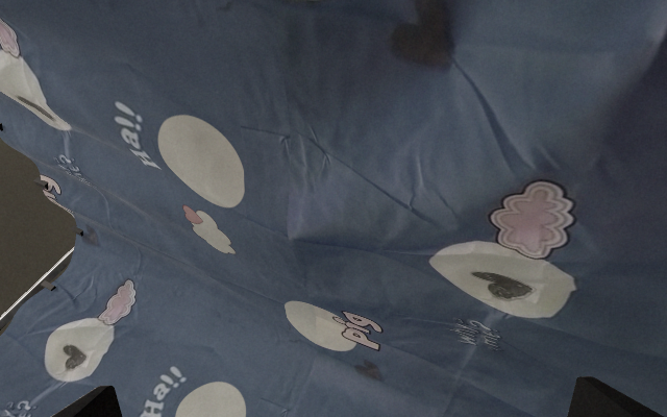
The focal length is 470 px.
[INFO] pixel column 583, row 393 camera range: 97 millimetres
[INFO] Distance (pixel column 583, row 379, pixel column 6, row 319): 1131 millimetres
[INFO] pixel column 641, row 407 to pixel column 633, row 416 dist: 5 millimetres
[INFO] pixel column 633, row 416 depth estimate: 81 millimetres
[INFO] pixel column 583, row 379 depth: 97 millimetres
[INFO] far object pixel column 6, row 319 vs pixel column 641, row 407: pixel column 6, row 319
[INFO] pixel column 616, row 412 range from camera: 86 millimetres
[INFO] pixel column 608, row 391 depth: 91 millimetres
